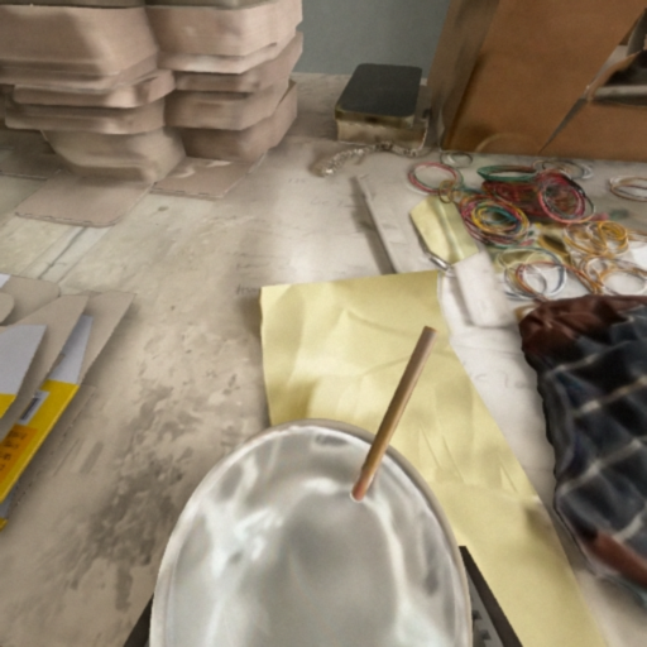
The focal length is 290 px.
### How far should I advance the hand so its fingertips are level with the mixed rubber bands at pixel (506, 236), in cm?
14.0

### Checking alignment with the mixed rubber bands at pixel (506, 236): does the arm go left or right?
right

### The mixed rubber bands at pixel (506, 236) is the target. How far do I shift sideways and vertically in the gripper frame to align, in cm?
13.2 right; 11.6 up

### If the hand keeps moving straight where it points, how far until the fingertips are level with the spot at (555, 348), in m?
0.076

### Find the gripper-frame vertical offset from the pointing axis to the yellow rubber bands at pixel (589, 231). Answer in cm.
12.1 up

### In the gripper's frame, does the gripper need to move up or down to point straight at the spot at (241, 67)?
up

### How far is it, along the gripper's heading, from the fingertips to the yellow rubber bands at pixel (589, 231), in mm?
153

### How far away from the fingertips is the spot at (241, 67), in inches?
12.1

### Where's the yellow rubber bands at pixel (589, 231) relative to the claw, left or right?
right

